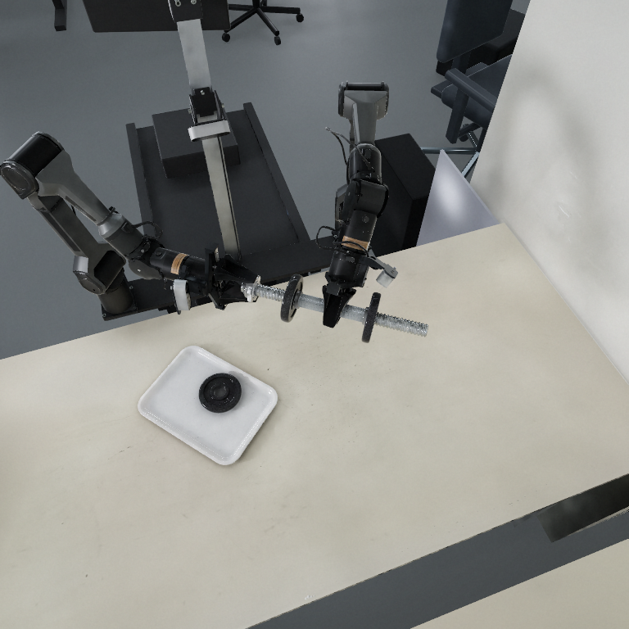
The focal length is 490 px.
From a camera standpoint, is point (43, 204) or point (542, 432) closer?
point (43, 204)

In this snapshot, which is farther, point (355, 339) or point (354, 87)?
point (355, 339)

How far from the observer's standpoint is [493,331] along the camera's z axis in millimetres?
1201

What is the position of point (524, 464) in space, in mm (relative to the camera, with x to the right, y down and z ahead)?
(433, 310, 1015)

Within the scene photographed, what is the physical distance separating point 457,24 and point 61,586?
253.4 centimetres

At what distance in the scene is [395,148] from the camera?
194.5cm

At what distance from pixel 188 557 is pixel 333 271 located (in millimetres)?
592

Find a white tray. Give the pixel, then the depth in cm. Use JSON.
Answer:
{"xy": [226, 435], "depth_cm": 104.3}

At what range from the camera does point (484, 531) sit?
3.089 ft

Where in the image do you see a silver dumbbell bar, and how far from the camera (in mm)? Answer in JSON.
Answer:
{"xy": [414, 328], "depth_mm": 872}

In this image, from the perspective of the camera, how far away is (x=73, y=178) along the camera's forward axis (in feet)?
2.84

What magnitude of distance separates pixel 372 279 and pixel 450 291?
204 mm

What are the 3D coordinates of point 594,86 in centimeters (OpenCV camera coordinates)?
(56.9, -46.4, 100.1)

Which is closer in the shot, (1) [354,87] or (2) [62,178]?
(2) [62,178]

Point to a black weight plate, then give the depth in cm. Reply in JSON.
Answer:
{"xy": [232, 388], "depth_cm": 109.1}

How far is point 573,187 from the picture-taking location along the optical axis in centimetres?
112.6

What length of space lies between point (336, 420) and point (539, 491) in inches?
16.90

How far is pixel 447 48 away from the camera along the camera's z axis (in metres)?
2.34

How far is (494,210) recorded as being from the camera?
144.7 centimetres

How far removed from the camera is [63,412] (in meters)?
1.08
